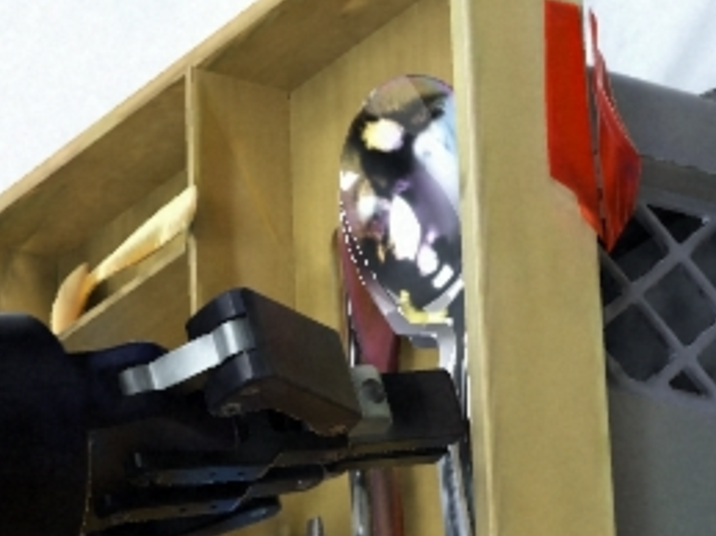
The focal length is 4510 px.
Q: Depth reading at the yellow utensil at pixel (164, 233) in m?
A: 1.42m.
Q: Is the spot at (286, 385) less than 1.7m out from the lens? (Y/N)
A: Y.
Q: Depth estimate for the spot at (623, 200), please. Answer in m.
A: 1.32m.
